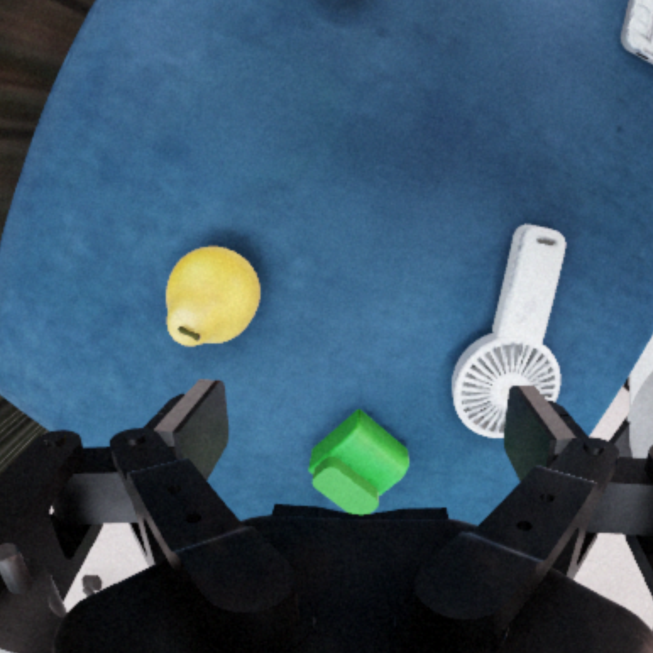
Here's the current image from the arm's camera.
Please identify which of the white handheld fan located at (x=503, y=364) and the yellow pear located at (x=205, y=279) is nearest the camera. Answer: the yellow pear
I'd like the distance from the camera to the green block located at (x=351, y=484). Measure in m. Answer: 0.39 m
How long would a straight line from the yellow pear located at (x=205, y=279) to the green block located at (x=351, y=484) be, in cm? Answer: 20 cm
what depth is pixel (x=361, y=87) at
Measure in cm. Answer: 34 cm
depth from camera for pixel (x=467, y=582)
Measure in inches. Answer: 2 in
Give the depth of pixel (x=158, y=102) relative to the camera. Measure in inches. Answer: 14 in
